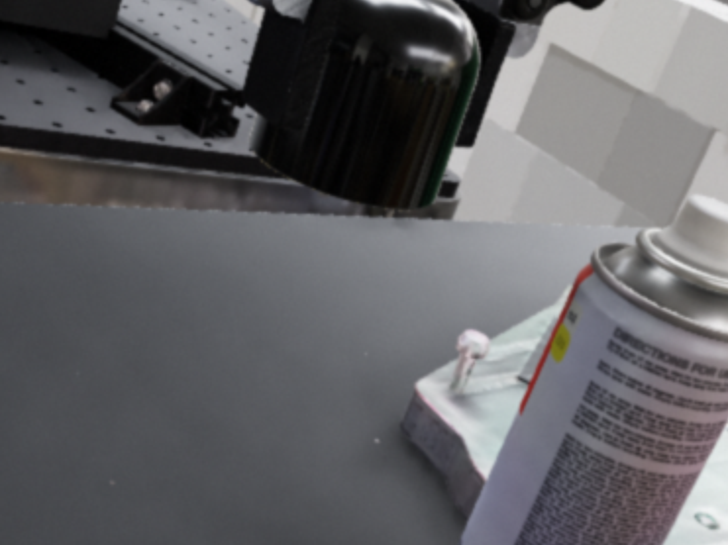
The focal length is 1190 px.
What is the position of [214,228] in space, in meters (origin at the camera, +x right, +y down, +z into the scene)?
(-0.078, -0.023, 0.622)

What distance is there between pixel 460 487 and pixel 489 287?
0.789 ft

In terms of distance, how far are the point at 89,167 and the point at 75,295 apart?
0.468ft

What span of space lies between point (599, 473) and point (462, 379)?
186 millimetres

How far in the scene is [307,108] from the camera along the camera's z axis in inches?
11.40

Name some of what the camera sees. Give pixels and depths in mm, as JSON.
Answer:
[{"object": "black lid", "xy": [393, 128], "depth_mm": 290}]

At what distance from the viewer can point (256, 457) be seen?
1.439 ft

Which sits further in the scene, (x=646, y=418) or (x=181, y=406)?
(x=181, y=406)

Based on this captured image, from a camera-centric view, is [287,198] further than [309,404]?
Yes

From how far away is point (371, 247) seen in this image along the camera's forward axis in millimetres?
672

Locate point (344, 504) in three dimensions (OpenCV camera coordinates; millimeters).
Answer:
(-7, 84, 430)

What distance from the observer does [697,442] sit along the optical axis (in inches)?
12.04

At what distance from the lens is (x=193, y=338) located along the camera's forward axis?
1.660ft

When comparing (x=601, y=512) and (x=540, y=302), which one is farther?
(x=540, y=302)

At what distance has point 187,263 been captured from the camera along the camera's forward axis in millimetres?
571

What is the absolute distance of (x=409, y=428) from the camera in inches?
19.18

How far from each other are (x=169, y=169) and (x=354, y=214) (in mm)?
135

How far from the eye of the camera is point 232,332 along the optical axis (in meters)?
0.523
